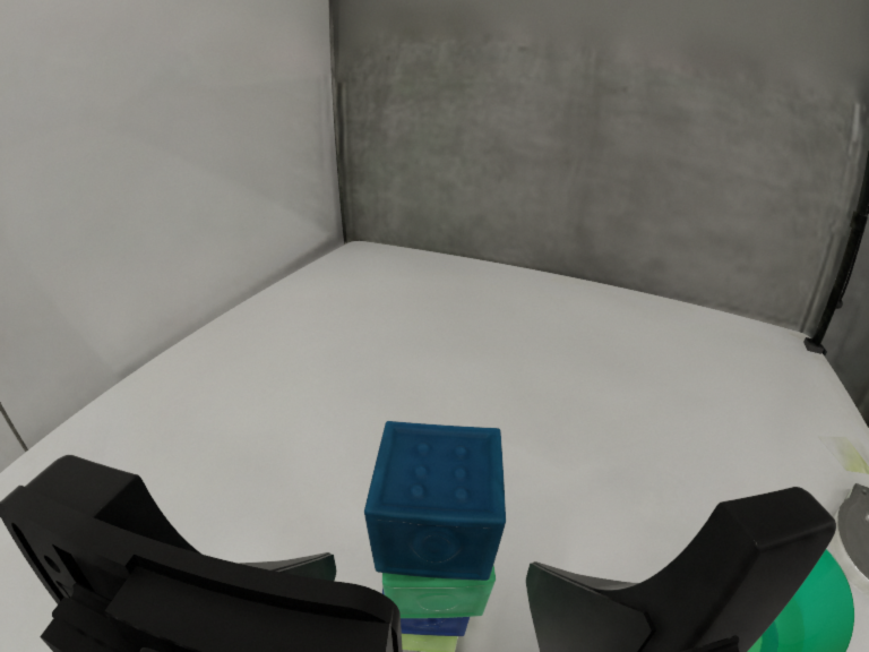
For the tool to point directly at the blue block located at (445, 489), does it move up or down in the camera picture?
A. down
B. up
B
Should the end effector go left or right so it's aligned with the spot at pixel (289, 504)?
A. right
B. left
B
to reach the green block located at (444, 594) the gripper should move how much each direction in its frame
A. right by 0.5 cm, down by 5.0 cm, forward by 2.4 cm
B. right by 0.5 cm, up by 5.0 cm, forward by 2.4 cm
A
how much distance between gripper fingers and the spot at pixel (207, 446)
A. 82.3 cm
B. 28.7 cm
C. 40.7 cm
D. 57.9 cm
C
What is the projected distance from the fingertips to the blue block located at (445, 489) along the approach direction?
A. 1.5 cm
B. 2.7 cm
C. 5.0 cm
D. 9.2 cm
B
how far ahead of the gripper tips is the spot at pixel (289, 504) along its axis
A. 9.0 cm
B. 13.3 cm
C. 19.8 cm
D. 6.0 cm
C
Estimate how far the blue block located at (445, 489) sits to the left or right of the gripper tips. Measure in centimetres.
Right by 0.5 cm.
How far do the fingertips need to slide left or right to match up with the spot at pixel (360, 435)?
A. left by 9.8 cm
B. right by 9.8 cm
A
